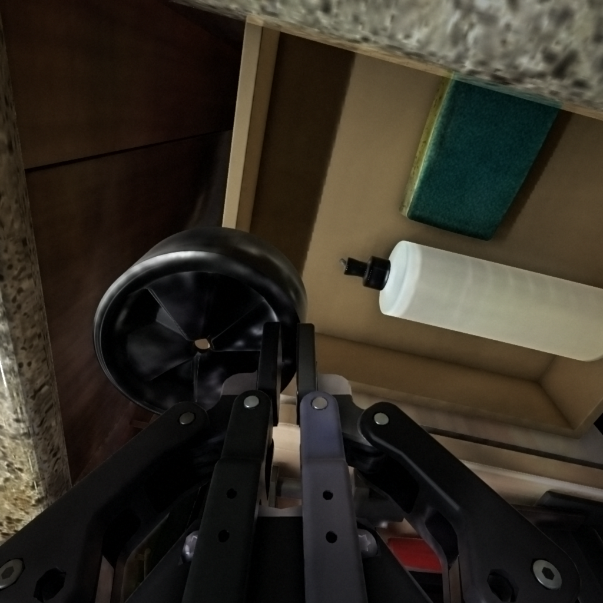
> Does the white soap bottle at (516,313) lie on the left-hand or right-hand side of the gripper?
right
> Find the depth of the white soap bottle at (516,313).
around 10.5 inches
